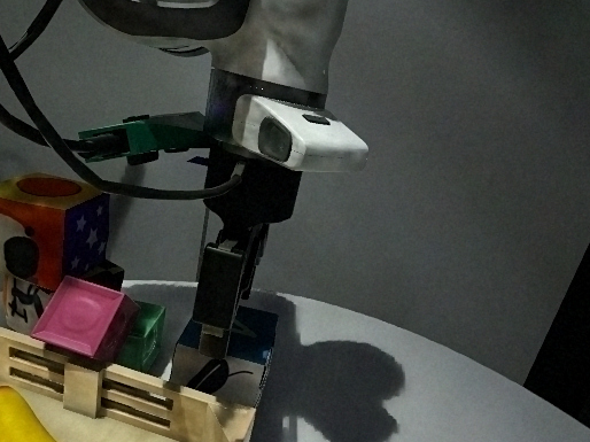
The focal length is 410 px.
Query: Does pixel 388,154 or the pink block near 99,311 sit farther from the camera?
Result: Probably pixel 388,154.
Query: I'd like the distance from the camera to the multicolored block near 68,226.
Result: 36.3 cm.
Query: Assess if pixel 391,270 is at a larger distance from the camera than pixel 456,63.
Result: yes
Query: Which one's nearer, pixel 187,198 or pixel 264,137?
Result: Pixel 187,198 sits closer.
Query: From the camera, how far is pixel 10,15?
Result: Estimated at 118.2 cm.
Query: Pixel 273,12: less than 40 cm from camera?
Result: yes
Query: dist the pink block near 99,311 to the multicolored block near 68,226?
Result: It comes to 8.1 cm.
